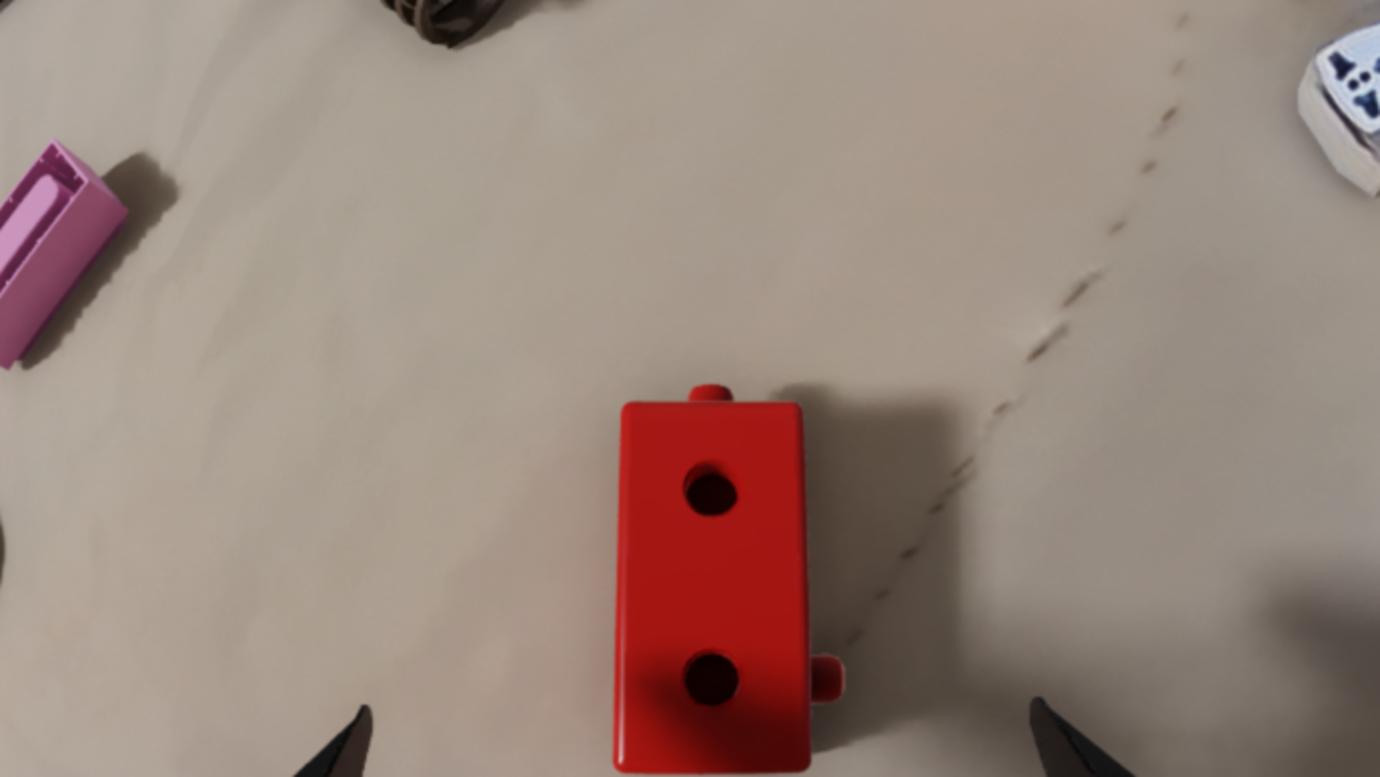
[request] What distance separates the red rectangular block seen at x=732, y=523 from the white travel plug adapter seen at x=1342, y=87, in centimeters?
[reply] ~22.6 cm
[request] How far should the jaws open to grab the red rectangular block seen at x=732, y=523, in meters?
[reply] ~0.034 m
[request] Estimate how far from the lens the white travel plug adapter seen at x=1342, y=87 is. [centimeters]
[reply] ~23.9 cm
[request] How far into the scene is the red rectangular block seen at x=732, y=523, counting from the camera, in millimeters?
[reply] ~172 mm
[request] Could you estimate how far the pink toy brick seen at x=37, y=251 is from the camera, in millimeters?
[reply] ~242 mm
